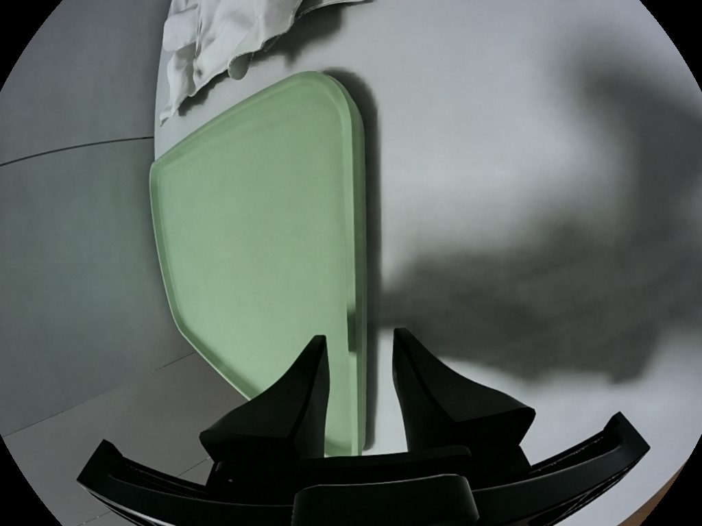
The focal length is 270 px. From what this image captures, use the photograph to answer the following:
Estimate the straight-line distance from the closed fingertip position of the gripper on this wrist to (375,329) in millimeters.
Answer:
20

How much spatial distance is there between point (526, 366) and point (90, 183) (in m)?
0.519

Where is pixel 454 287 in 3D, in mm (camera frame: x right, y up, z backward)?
(42, -10, -104)

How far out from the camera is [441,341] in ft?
0.370

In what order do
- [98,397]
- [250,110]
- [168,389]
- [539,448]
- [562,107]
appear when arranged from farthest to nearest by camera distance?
[168,389] → [98,397] → [250,110] → [539,448] → [562,107]

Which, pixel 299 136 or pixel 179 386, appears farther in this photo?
pixel 179 386

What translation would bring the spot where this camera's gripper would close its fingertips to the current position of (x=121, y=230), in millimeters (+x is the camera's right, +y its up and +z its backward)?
(-367, 88, -198)

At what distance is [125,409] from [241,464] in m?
0.546

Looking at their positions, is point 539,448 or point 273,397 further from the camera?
point 539,448

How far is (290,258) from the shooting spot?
15.7 centimetres

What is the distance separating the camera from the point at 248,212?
17.4cm

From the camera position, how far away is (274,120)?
0.453 ft

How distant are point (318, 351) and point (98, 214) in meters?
0.429

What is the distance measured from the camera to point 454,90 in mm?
82

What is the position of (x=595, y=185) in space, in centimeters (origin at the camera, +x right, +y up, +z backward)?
(8.2, 2.6, -6.1)

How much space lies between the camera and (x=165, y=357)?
39.2 cm

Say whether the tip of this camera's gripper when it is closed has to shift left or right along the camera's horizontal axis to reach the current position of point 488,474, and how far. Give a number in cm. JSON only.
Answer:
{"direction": "right", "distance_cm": 2.9}

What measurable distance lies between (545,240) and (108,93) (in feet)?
1.761

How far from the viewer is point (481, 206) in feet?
0.293

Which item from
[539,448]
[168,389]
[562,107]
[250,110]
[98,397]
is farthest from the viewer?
[168,389]

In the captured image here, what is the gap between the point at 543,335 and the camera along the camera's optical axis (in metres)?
0.084

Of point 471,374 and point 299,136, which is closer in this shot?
point 471,374

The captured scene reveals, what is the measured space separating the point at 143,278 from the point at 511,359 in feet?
1.609

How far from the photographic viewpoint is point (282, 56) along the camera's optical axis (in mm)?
126

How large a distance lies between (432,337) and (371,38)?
0.466ft

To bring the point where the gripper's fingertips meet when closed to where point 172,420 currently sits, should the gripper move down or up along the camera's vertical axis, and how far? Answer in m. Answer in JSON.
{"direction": "down", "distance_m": 0.308}

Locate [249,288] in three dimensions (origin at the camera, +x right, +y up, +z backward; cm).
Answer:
(-7.8, -2.0, -19.7)
